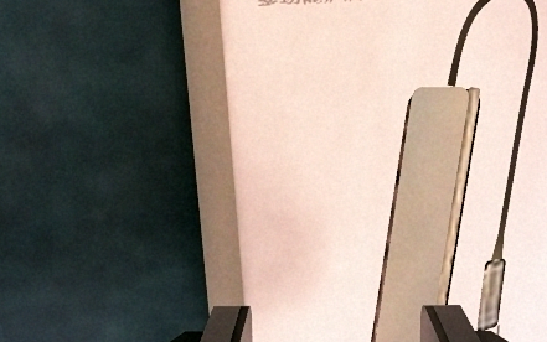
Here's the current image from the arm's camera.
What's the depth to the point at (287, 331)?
7.5 inches.
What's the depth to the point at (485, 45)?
8.1 inches.
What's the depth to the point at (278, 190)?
7.2 inches.
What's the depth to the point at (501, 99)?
8.3 inches.
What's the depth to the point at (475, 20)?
7.9 inches.
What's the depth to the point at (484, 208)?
8.5 inches.
